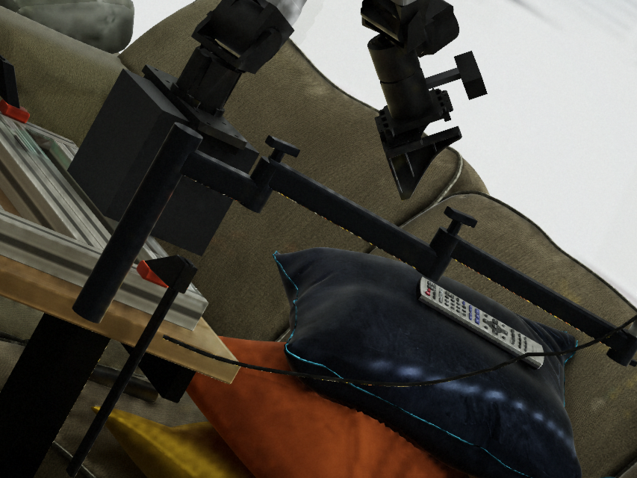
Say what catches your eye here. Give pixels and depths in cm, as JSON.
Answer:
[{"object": "grey remote", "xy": [434, 296], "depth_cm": 348.2}]

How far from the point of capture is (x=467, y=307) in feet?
11.533

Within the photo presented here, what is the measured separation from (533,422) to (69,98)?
44.13 inches

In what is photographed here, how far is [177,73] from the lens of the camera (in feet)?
14.083

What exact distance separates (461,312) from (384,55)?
1.151ft

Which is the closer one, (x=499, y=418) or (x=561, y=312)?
(x=561, y=312)

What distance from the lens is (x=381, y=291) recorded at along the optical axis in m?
3.463

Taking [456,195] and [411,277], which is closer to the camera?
[411,277]

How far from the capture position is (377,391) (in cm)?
335.0

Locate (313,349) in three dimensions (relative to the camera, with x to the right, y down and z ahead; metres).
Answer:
(-0.006, 0.137, 3.326)

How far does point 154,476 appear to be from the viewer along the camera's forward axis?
132.07 inches

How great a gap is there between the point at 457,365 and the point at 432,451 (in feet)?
0.370

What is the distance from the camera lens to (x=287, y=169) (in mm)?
2809

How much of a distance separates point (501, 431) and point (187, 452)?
0.395 metres

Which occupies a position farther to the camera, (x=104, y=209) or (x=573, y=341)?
(x=573, y=341)

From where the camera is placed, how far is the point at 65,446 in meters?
3.391

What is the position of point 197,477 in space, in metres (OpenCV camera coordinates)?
(-0.149, 0.293, 3.316)

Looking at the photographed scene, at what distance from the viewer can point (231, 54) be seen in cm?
318.3
